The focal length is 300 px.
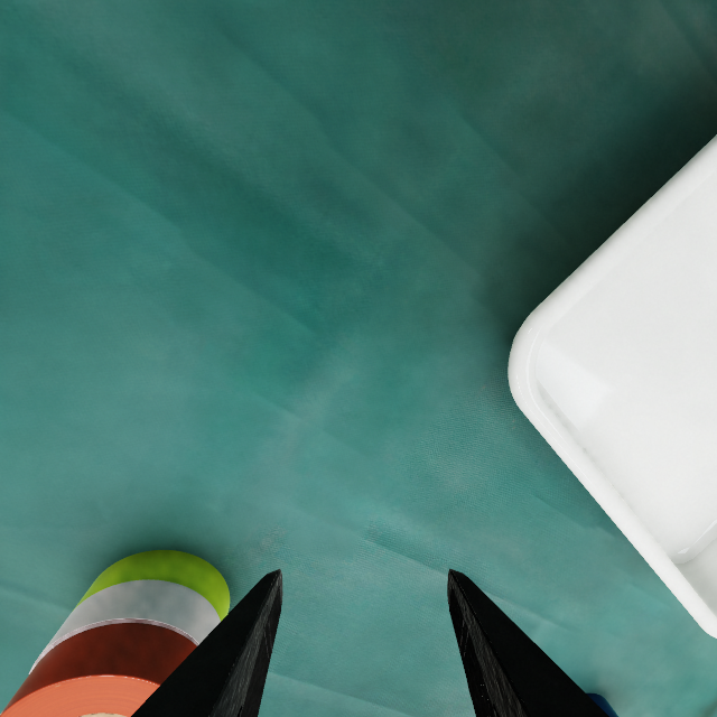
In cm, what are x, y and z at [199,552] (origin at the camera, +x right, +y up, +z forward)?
(-9.1, -11.1, 17.3)

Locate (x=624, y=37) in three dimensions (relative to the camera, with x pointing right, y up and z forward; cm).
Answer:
(13.6, 16.4, 15.4)

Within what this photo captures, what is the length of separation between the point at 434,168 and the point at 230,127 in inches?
3.80

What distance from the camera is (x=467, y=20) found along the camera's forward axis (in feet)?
0.462

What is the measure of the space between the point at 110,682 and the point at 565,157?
31.1 cm

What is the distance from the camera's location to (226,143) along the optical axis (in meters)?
0.135

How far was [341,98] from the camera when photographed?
0.139 metres

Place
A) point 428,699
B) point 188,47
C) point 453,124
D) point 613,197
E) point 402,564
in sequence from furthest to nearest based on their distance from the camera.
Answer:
point 428,699 > point 402,564 > point 613,197 > point 453,124 > point 188,47

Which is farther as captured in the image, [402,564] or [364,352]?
[402,564]

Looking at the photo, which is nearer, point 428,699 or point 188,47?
point 188,47

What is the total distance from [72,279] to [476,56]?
8.45 inches

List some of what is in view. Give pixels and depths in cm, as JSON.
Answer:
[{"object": "yellow tape", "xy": [154, 561], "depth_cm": 16.1}, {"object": "white tape", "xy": [117, 603], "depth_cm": 13.8}]

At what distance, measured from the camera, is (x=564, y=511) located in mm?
213

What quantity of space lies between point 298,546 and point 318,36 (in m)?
0.260

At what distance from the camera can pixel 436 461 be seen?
18.7 cm

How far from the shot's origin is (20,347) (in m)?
0.138

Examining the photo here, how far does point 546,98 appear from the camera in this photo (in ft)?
0.504

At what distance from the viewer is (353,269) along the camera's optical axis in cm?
15.5
